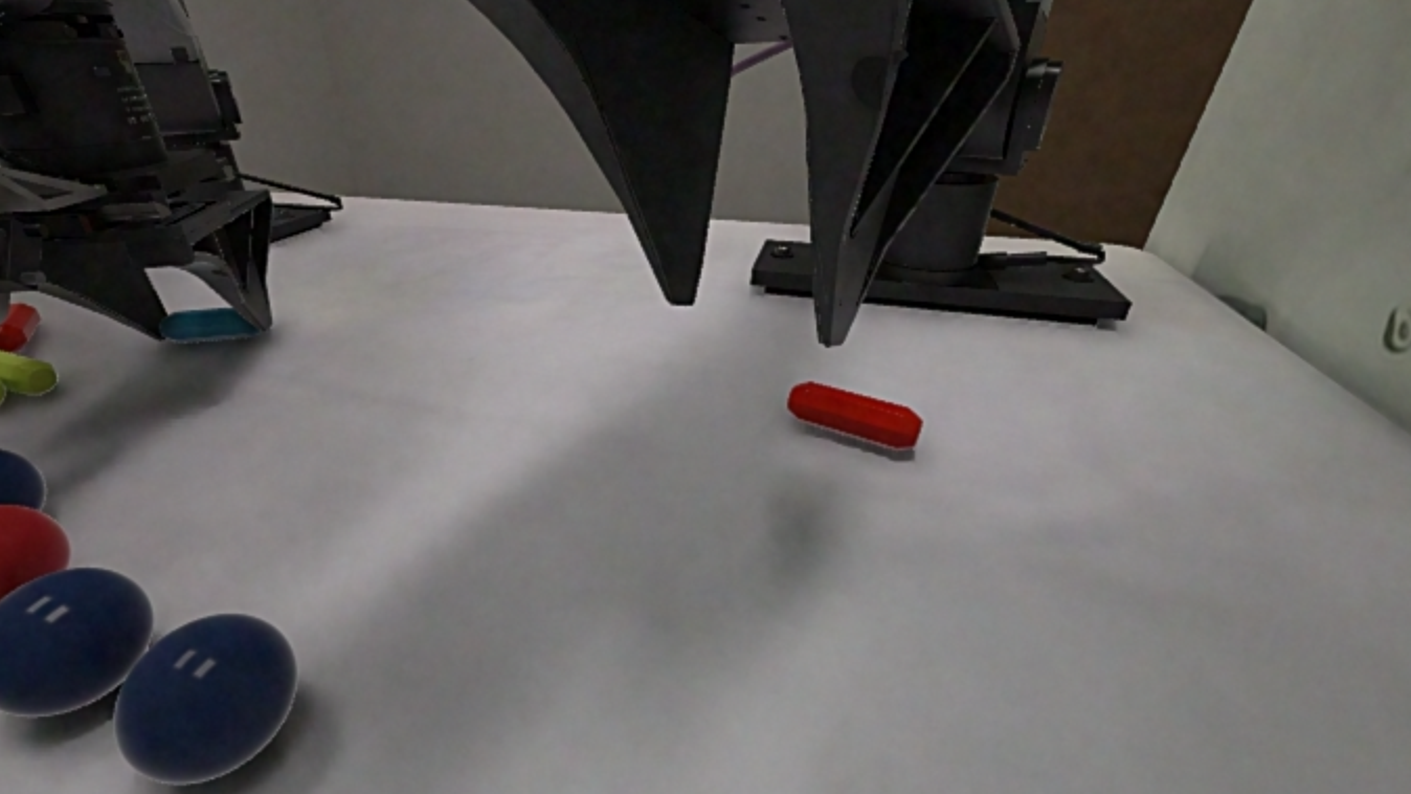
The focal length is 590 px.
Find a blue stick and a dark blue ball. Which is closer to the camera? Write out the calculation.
Blue stick: pixel (210, 327), depth ≈ 33.4 cm
Dark blue ball: pixel (193, 690), depth ≈ 12.0 cm
Depths: 12.0 < 33.4
Closer: dark blue ball
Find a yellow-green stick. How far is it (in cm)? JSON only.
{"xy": [28, 373], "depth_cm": 28.1}
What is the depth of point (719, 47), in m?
0.172
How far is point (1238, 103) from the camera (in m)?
0.384
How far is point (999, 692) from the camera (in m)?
0.148
